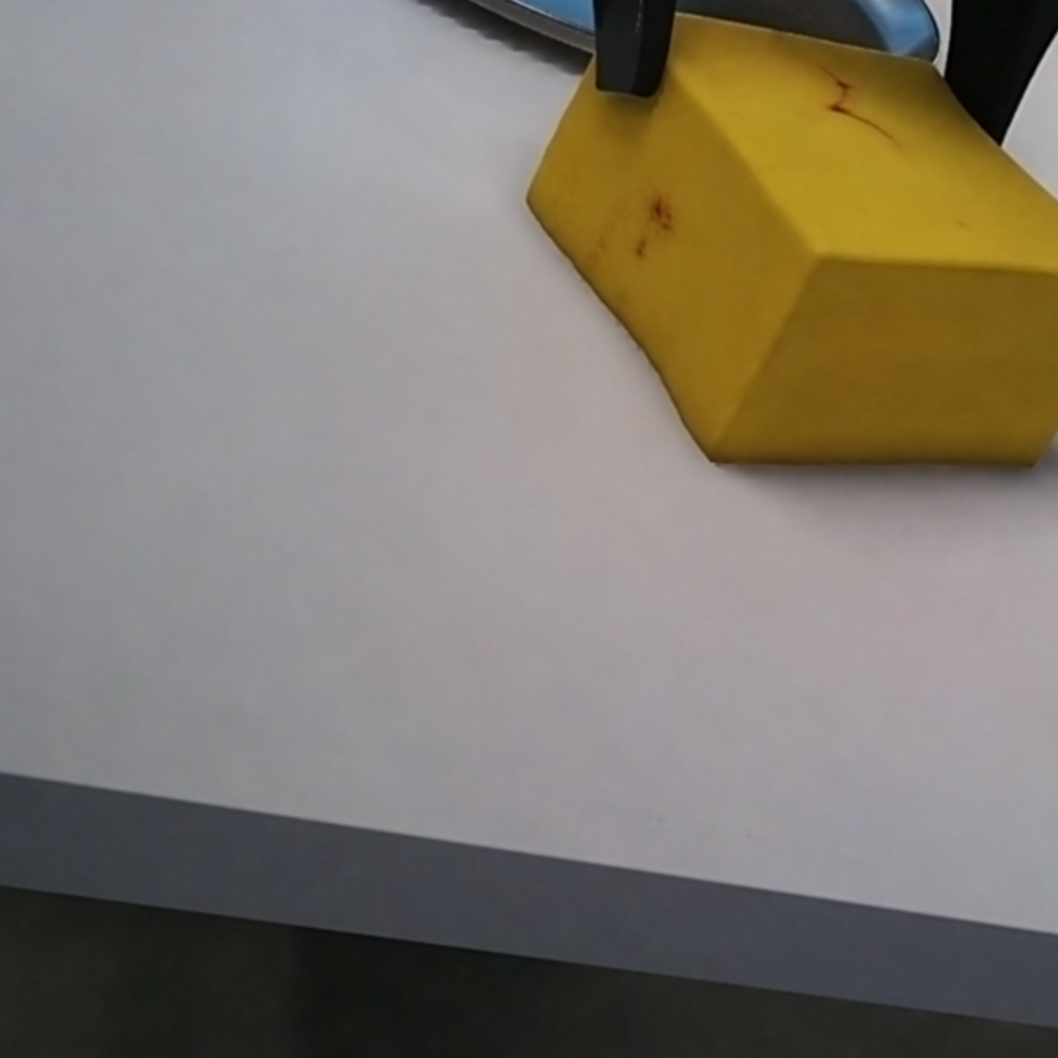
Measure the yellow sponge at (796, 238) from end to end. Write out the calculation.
Real span ≈ 13.6 cm
Opposite edges: (653, 97), (1029, 468)
Span in the image = √((1029 − 653)² + (468 − 97)²) = 528 px
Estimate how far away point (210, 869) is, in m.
0.338
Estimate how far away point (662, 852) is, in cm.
36.1
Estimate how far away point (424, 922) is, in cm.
35.4
